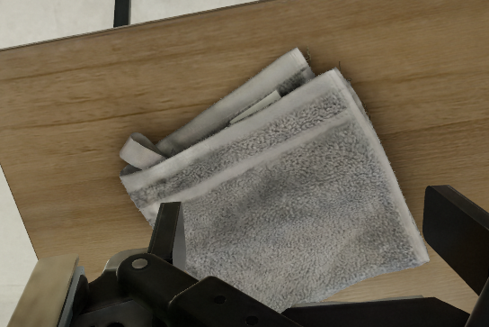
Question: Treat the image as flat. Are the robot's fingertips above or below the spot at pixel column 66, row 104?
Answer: below

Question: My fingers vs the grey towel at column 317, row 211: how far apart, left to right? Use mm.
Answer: right by 45mm

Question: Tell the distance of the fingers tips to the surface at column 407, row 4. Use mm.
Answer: 187mm

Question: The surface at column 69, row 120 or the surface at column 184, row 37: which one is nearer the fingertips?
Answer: the surface at column 184, row 37

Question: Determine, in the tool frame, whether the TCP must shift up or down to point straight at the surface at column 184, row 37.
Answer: up

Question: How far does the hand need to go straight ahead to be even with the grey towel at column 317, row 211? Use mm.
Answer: 129mm

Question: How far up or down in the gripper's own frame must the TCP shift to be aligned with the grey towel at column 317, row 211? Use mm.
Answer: down by 68mm

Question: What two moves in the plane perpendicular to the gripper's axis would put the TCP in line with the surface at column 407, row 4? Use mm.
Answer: right by 97mm, then up by 75mm

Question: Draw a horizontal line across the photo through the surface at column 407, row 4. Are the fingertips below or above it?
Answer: below

